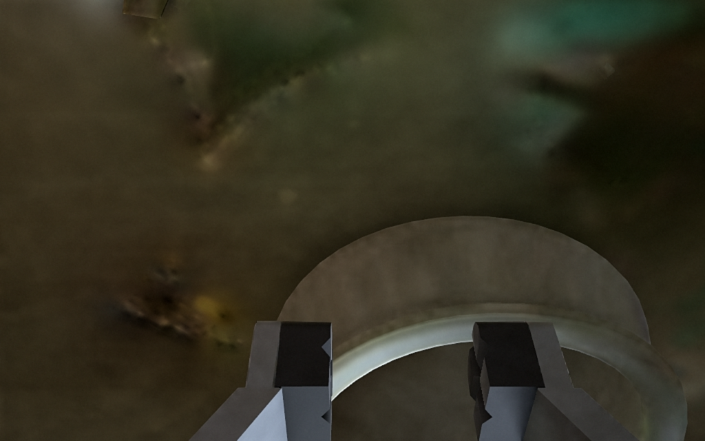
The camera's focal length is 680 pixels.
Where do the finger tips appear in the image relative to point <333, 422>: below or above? Above.
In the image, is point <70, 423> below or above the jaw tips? Below.
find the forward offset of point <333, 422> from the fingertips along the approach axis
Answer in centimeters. 6.1
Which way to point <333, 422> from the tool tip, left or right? left
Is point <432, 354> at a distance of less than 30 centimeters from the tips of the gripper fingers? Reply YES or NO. YES.
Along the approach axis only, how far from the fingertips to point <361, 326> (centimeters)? 3.8
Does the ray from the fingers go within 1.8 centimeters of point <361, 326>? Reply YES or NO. NO.
